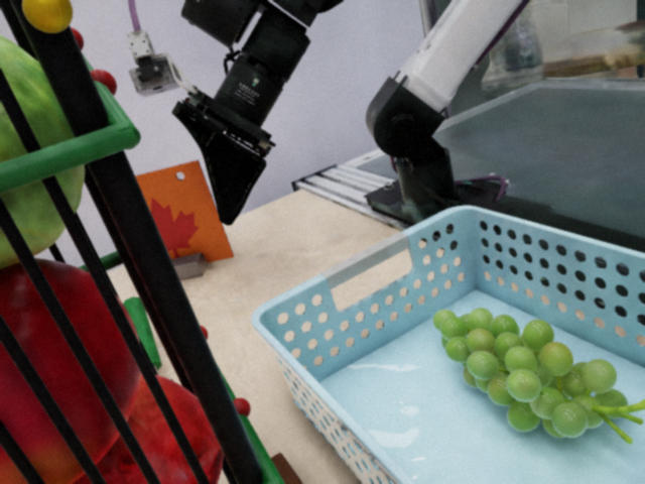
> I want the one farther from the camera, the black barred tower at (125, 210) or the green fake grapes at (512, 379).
the green fake grapes
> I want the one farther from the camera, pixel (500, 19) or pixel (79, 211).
pixel (79, 211)
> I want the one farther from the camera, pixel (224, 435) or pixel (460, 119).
pixel (460, 119)
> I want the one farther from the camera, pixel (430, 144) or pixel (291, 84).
pixel (291, 84)
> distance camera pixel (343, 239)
63.5 cm
